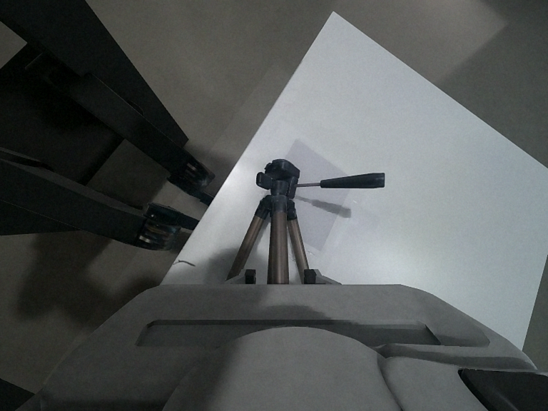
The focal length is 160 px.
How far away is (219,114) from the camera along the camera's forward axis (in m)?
1.073

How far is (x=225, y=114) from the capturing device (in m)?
1.079

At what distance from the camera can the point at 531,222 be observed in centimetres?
42.2

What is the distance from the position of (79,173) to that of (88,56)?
13.36 inches

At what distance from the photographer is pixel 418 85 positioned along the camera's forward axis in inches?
15.88

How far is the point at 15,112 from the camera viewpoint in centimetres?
52.0

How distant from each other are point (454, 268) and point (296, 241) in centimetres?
39.7

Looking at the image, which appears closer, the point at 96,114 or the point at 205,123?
the point at 96,114

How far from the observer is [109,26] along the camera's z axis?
3.330ft

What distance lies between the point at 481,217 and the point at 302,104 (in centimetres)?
50.7

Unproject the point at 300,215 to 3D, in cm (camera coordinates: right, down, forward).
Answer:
(5.2, 1.9, 33.0)

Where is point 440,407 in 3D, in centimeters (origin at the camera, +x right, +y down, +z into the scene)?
(3.5, 4.3, 3.5)

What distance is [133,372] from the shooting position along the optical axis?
0.201 feet

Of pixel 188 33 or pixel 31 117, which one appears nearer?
pixel 31 117

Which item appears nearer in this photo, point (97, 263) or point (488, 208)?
point (488, 208)

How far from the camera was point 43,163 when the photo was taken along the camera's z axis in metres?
0.520

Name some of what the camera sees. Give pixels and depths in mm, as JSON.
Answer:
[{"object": "tripod", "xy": [275, 169], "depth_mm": 267}]

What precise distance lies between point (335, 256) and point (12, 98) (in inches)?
42.15
